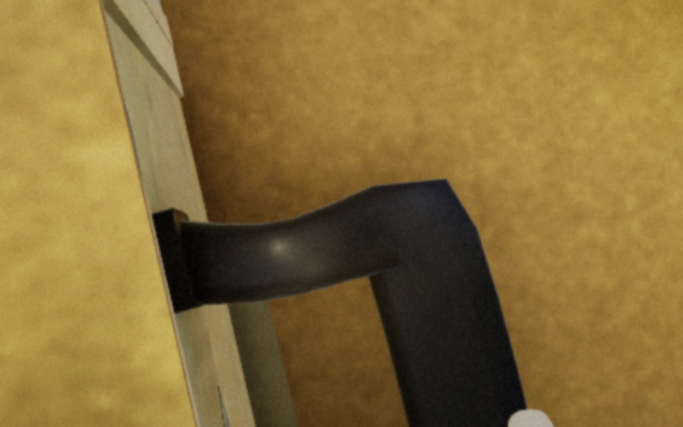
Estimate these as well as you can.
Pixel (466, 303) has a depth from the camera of 27.4cm.
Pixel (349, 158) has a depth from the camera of 43.1cm.
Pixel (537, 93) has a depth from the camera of 43.5cm.
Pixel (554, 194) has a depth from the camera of 43.4cm.
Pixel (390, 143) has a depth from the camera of 43.2cm.
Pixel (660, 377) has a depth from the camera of 43.3cm.
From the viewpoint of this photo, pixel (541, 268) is 43.3cm away.
